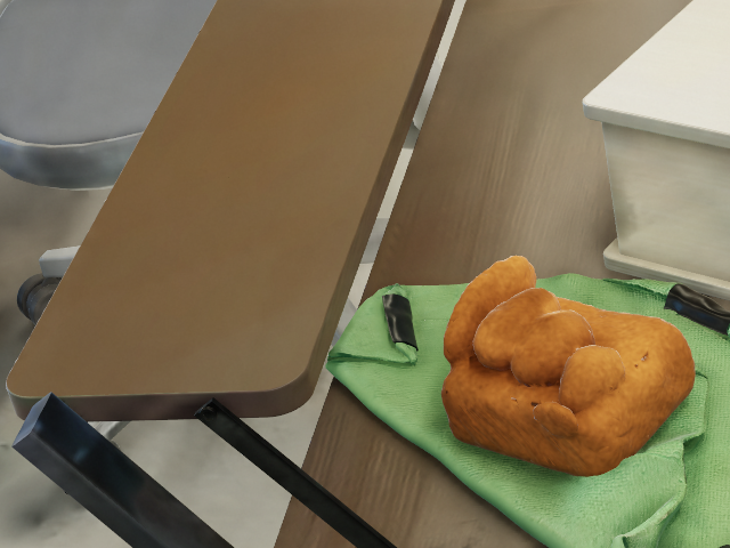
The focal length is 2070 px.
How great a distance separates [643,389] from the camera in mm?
1005

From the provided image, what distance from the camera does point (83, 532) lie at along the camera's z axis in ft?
7.17

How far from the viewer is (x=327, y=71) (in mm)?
1162

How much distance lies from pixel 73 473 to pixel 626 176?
1.212ft

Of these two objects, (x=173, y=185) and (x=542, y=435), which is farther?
(x=173, y=185)

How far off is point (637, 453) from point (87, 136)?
106.7 centimetres

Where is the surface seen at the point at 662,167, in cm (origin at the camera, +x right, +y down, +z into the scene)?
(16.0, -5.7, 111.0)

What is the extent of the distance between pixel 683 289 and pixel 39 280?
1.49 metres

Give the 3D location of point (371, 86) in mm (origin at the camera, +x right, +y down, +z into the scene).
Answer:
(3, -103, 1138)

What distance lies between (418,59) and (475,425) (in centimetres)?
23.1

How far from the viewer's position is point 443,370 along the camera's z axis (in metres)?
1.12

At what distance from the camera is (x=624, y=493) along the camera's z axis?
0.99m

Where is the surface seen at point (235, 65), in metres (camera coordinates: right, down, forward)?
(-0.075, -0.120, 1.190)

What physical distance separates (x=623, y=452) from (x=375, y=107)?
24.3 centimetres

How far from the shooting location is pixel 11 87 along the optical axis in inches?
82.11

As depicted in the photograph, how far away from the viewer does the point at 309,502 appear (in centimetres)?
94.9

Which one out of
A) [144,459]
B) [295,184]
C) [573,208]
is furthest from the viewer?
[144,459]

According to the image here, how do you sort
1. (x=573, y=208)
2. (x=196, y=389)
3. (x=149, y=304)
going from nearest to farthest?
(x=196, y=389) < (x=149, y=304) < (x=573, y=208)

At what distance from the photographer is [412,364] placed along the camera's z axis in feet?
3.69

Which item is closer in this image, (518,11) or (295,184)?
(295,184)

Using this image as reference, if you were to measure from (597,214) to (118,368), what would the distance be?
37.4 centimetres

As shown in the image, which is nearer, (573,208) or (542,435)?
(542,435)

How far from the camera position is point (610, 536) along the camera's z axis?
0.97 metres
